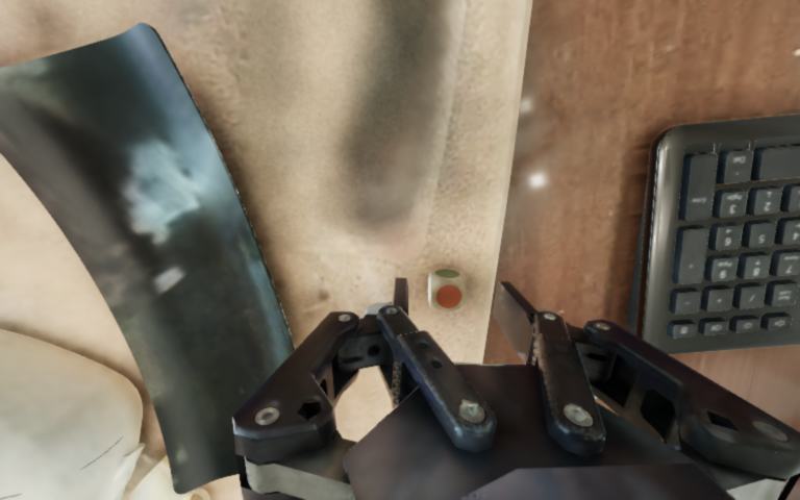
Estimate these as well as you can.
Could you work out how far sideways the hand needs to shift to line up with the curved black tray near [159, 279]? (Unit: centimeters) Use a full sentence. Laterally, the curved black tray near [159, 279] lies away from the gripper tips by 18 cm to the left.
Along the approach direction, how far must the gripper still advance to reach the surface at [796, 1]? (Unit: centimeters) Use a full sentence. The gripper's remaining advance to be level with the surface at [796, 1] is 3 cm.
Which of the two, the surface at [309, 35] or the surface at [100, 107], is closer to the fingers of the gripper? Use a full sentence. The jaws are nearer to one of the surface at [309, 35] and the surface at [100, 107], namely the surface at [309, 35].
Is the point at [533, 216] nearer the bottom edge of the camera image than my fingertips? No.
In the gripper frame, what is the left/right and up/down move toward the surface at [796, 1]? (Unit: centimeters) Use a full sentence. The sideways and vertical offset from the gripper's axis to the surface at [796, 1] is 18 cm to the right and 15 cm up.
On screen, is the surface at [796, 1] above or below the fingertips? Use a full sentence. The surface at [796, 1] appears above the fingertips in the picture.
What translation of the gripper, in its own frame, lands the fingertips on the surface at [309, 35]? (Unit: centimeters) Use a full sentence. The fingertips will meet the surface at [309, 35] after a gripper-frame move of 8 cm to the left, 14 cm up and 2 cm forward.
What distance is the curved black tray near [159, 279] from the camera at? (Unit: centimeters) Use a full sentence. The distance from the camera to the curved black tray near [159, 279] comes out to 19 cm.
